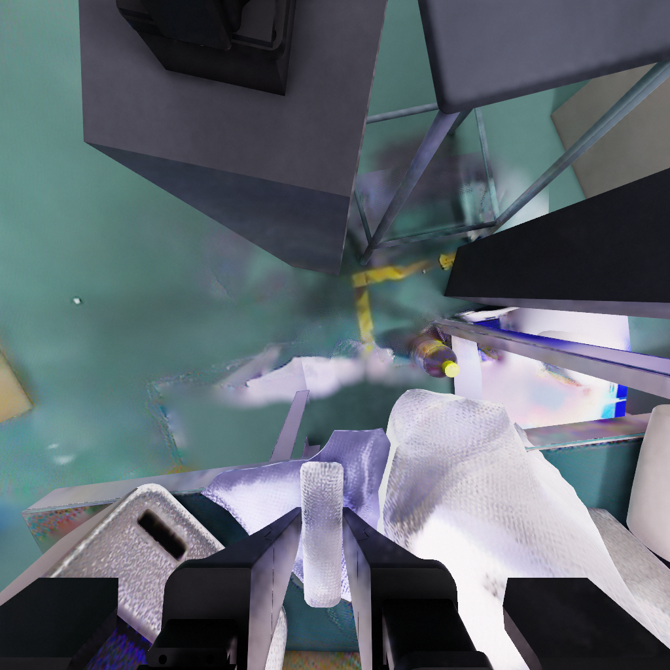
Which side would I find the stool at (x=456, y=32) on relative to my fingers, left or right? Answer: right
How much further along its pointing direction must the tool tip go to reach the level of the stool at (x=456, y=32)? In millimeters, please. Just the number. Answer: 17
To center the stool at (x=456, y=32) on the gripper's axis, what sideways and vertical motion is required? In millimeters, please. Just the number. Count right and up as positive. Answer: (123, 408)
